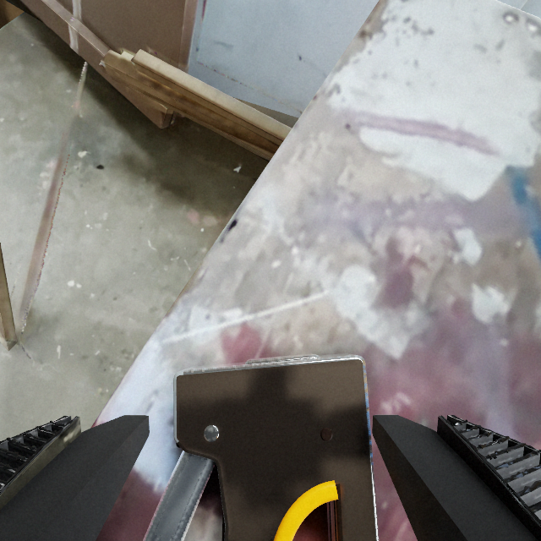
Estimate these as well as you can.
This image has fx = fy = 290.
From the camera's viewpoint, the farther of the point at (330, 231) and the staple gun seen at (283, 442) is the point at (330, 231).
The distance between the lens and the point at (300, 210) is 6.3 inches.
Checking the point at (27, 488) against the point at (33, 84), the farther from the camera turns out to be the point at (33, 84).
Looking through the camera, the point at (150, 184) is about 27.5 inches away.
